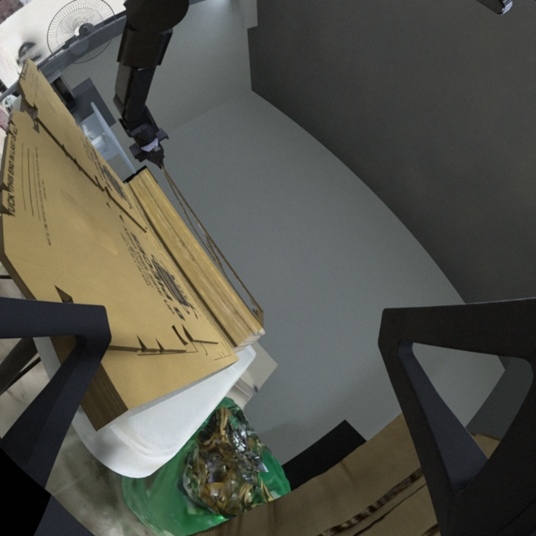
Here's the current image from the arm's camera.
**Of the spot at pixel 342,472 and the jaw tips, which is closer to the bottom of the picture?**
the spot at pixel 342,472

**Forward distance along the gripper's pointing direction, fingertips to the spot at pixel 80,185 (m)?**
approx. 0.139 metres

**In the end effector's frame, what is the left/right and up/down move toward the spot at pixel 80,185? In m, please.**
left 0.177 metres, up 0.075 metres

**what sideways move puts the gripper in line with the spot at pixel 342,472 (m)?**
right 0.112 metres

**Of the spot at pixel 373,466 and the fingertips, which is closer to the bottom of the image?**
the spot at pixel 373,466

